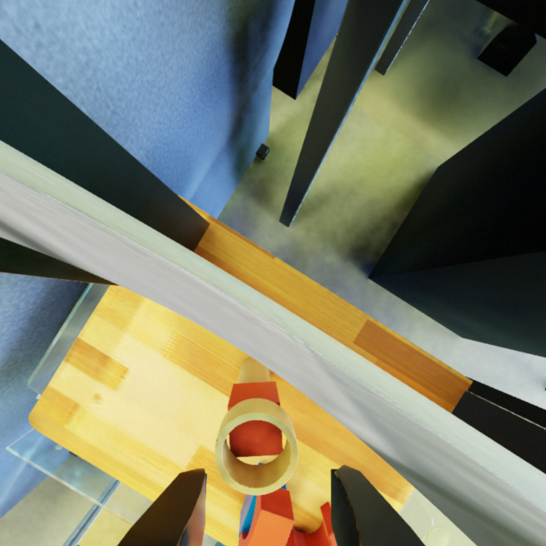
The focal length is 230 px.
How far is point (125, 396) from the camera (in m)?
0.244
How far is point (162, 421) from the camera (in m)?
0.245
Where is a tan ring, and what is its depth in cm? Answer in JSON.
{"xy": [279, 468], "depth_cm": 11.7}
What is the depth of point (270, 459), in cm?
24.6
